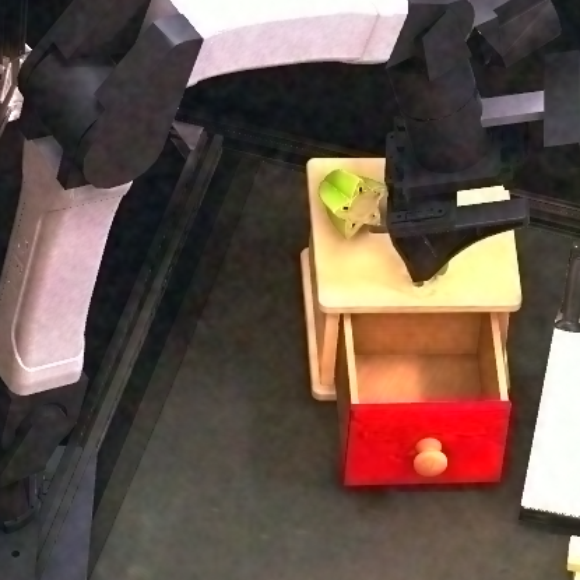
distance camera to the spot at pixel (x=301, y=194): 321 cm
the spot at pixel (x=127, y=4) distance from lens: 268 cm
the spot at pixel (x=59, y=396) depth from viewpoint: 285 cm
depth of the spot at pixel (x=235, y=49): 270 cm
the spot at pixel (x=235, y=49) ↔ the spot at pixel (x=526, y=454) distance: 49 cm
